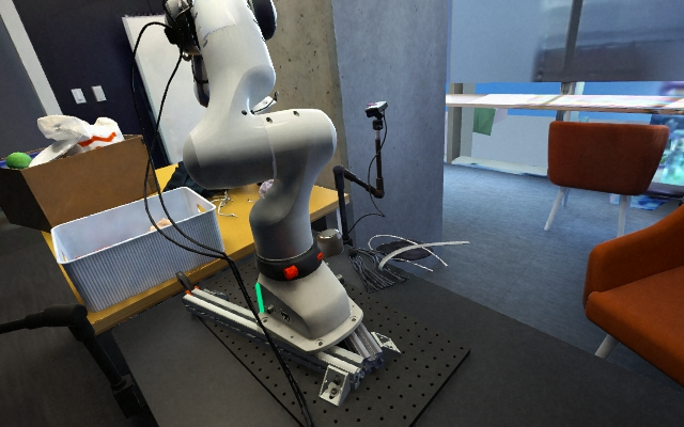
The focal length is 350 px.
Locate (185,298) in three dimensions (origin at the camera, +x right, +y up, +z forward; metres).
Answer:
(-0.361, -0.196, 0.800)

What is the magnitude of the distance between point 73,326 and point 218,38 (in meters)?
0.522

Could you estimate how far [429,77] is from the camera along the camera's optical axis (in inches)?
63.84

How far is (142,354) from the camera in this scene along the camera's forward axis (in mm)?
725

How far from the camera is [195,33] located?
660 millimetres

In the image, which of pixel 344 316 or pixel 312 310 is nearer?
pixel 312 310

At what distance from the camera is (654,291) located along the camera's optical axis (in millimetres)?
1135

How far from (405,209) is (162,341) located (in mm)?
1256

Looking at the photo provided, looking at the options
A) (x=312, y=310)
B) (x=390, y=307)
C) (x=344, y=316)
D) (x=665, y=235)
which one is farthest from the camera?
(x=665, y=235)

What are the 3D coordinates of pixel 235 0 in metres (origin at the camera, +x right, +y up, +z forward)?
(-0.179, 0.358, 0.584)

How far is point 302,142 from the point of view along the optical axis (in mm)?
562

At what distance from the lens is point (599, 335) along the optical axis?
154.3 centimetres

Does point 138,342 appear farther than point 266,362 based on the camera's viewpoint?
Yes

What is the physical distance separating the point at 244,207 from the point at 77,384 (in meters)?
1.179

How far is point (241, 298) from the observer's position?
0.844 metres

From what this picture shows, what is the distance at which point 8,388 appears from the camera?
1.623m

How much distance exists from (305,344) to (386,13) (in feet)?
4.057

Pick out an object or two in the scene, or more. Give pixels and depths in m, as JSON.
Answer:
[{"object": "white bag", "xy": [72, 124], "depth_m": 1.371}, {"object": "chair", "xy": [642, 146], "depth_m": 1.767}]
